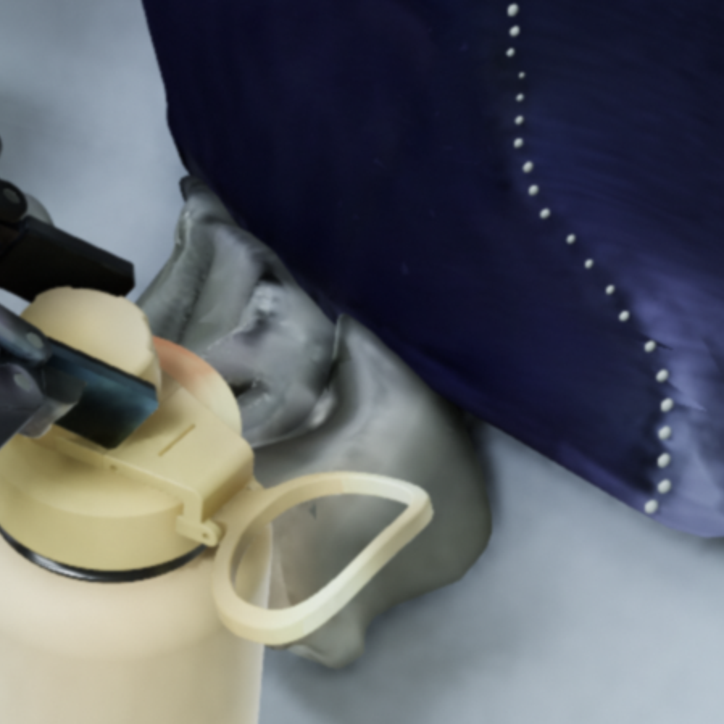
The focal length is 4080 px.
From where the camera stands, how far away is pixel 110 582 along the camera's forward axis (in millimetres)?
1081

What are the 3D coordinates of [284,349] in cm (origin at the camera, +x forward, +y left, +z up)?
(136.7, 2.6, 0.4)

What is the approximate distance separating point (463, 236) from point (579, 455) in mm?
83

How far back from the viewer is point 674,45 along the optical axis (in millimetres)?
1355

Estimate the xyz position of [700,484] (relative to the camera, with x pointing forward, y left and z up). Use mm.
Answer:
(1310, -108, -39)

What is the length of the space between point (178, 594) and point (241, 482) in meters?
0.036

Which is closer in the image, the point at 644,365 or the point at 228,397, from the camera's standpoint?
the point at 228,397

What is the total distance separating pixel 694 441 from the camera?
4.290 feet

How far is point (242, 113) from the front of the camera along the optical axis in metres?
1.421

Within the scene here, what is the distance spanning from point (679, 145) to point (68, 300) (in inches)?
12.88

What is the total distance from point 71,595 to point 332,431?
27.2 cm

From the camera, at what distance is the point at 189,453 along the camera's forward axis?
1067 millimetres

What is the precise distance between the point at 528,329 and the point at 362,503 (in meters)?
0.080

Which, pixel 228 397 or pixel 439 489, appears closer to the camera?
pixel 228 397

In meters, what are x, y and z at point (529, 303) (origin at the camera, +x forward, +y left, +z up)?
(1.336, -0.055, 0.019)

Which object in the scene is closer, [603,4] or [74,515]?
[74,515]

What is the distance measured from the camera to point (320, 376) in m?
1.370

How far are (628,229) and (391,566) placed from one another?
0.441 ft

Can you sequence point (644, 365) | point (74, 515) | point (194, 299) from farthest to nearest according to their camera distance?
point (194, 299), point (644, 365), point (74, 515)

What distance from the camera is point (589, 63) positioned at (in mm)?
1348

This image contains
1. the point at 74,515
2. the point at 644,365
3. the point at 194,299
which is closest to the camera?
the point at 74,515

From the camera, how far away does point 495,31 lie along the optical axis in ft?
4.452

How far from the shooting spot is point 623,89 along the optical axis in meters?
1.347
